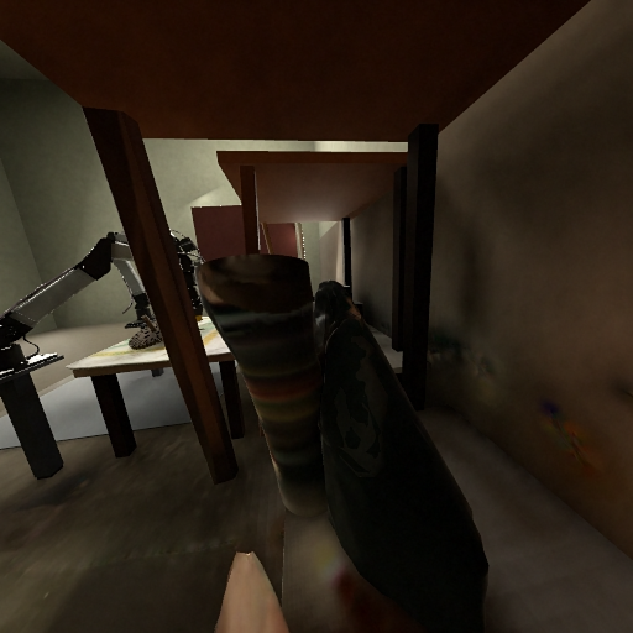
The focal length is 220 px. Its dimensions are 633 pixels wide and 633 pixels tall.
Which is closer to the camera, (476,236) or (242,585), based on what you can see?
(242,585)

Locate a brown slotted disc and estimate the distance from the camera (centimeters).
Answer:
(153, 336), 77.3 centimeters

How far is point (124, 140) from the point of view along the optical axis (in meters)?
0.373

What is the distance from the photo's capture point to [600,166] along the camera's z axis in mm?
295

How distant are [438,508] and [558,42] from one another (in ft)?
2.166

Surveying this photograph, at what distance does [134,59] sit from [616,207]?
66.4cm

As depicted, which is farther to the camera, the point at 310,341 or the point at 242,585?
the point at 310,341

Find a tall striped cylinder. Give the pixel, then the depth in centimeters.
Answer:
(257,314), 32.3 centimeters

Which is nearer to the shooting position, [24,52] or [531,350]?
[24,52]

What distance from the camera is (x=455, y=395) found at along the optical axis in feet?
1.993

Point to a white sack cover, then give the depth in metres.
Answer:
[104,357], 0.693 metres

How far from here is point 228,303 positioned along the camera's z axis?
321 mm

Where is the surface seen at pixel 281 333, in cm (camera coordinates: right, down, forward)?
(-5.4, 2.6, 33.6)

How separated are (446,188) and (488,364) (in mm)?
453

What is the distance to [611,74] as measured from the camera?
27.8 centimetres

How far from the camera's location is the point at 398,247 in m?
0.725

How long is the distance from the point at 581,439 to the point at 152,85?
0.857m

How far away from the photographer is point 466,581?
0.683 feet

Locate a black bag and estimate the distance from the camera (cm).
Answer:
(372,518), 26.3 cm

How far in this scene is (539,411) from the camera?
396mm

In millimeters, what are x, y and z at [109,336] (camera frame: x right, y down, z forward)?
(-2037, 201, 2147)
